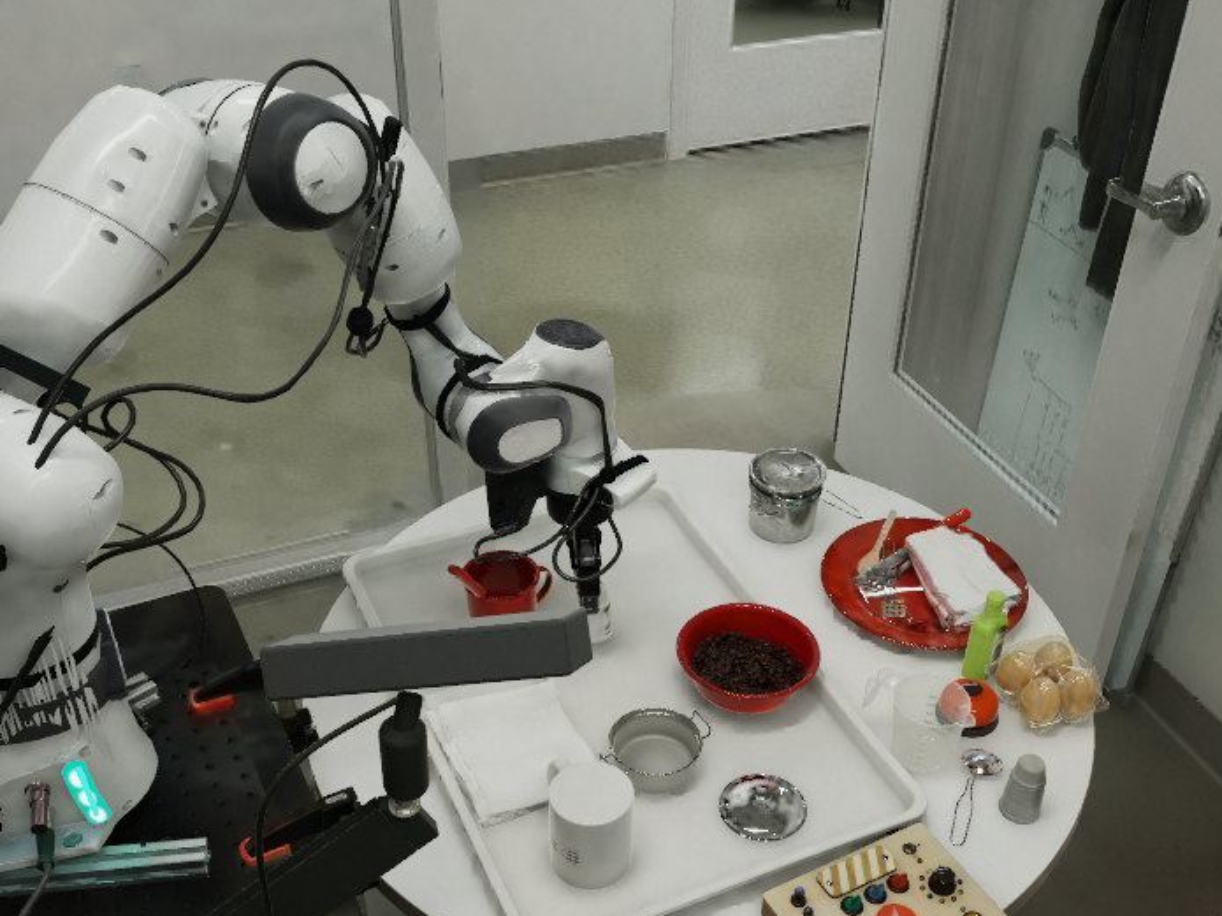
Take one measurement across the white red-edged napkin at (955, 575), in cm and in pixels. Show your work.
Real size ≈ 9.7 cm
Edges: (923, 589), (993, 560)
Size in pixels = √((993 − 923)² + (589 − 560)²) = 76 px
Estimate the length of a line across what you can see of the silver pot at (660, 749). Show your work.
Real size ≈ 9.9 cm
Edges: (613, 724), (696, 766)
Size in pixels = √((696 − 613)² + (766 − 724)²) = 93 px
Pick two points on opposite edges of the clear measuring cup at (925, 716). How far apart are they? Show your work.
Real size ≈ 11.1 cm
Edges: (894, 669), (952, 757)
Size in pixels = √((952 − 894)² + (757 − 669)²) = 105 px
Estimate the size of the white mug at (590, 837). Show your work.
Real size ≈ 12.5 cm
Edges: (590, 761), (590, 889)
Size in pixels = 889 − 761 = 128 px
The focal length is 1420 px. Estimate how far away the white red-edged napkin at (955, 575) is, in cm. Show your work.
Distance from the camera = focal length × real size ÷ size in pixels = 1420 × 9.7 ÷ 76 = 181.2 cm
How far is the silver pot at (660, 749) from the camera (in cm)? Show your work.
Distance from the camera = focal length × real size ÷ size in pixels = 1420 × 9.9 ÷ 93 = 151.2 cm
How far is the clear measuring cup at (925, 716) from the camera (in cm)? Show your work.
Distance from the camera = focal length × real size ÷ size in pixels = 1420 × 11.1 ÷ 105 = 150.1 cm
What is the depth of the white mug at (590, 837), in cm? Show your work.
Distance from the camera = focal length × real size ÷ size in pixels = 1420 × 12.5 ÷ 128 = 138.7 cm
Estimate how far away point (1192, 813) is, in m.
2.490
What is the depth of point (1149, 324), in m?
2.251
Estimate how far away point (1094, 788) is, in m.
2.528
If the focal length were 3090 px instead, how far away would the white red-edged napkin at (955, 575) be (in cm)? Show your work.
Distance from the camera = focal length × real size ÷ size in pixels = 3090 × 9.7 ÷ 76 = 394.4 cm
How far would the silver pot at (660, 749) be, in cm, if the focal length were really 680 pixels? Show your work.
Distance from the camera = focal length × real size ÷ size in pixels = 680 × 9.9 ÷ 93 = 72.4 cm
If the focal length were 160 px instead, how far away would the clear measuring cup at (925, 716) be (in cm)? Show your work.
Distance from the camera = focal length × real size ÷ size in pixels = 160 × 11.1 ÷ 105 = 16.9 cm
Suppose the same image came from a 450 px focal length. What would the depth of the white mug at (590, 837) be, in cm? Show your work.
Distance from the camera = focal length × real size ÷ size in pixels = 450 × 12.5 ÷ 128 = 43.9 cm
